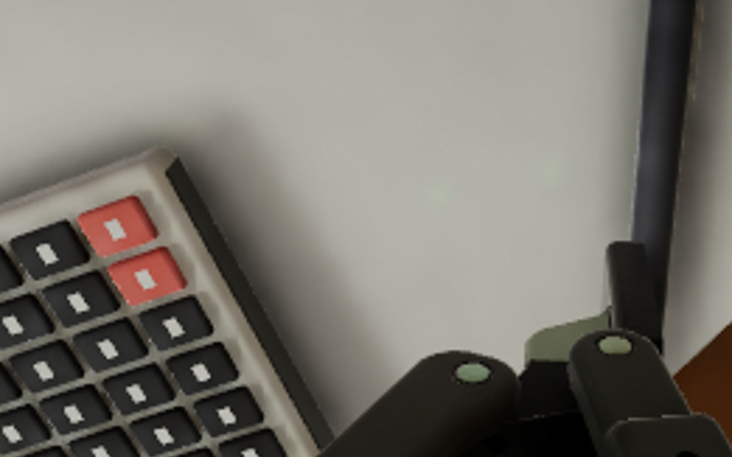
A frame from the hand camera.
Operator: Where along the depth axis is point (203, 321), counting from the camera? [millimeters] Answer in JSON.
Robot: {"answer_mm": 232}
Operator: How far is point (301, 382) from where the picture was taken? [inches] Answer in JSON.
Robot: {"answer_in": 9.8}
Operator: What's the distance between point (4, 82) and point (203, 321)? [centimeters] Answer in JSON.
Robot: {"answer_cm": 6.5}
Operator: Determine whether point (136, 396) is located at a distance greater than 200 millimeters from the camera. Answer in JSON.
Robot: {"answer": true}
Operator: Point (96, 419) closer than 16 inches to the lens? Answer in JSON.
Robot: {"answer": true}
